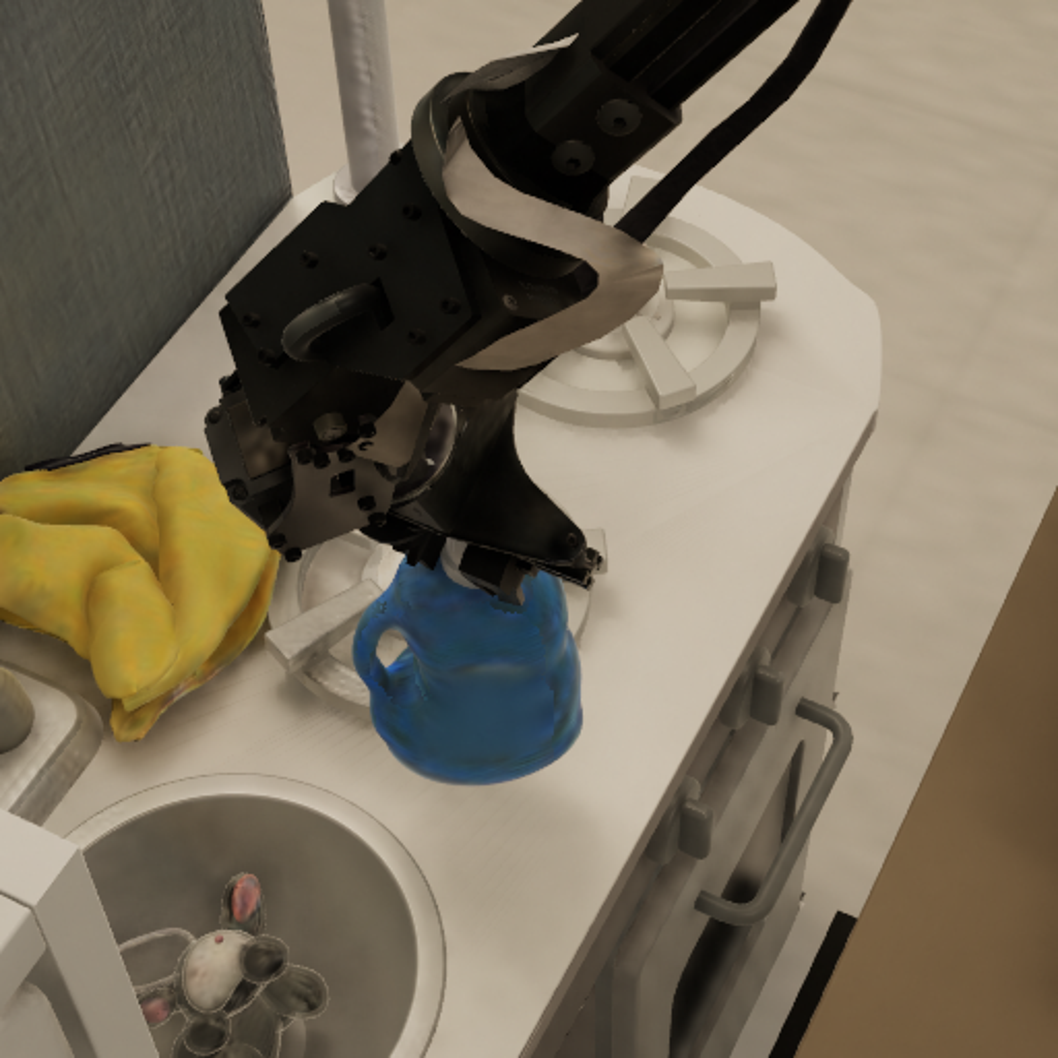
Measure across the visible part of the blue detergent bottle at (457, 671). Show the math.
True size ≈ 7.5 cm
Opposite edges: (355, 671), (580, 671)
Size in pixels = 580 - 355 = 225 px
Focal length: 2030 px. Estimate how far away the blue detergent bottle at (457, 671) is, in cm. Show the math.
Depth = focal length * true size / size in pixels = 2030 * 7.5 / 225 = 67.7 cm
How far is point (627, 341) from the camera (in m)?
0.87
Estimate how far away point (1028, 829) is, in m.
0.62
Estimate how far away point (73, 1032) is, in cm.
34.0
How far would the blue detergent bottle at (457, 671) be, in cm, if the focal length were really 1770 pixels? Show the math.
Depth = focal length * true size / size in pixels = 1770 * 7.5 / 225 = 59.0 cm
